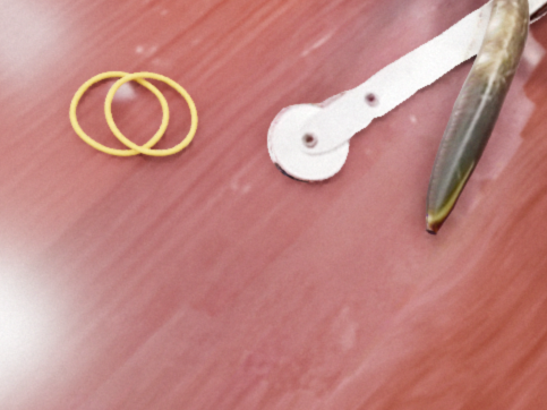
**Would you mind estimating how wide the rubber band near (125, 139) is?**
3.3 cm.

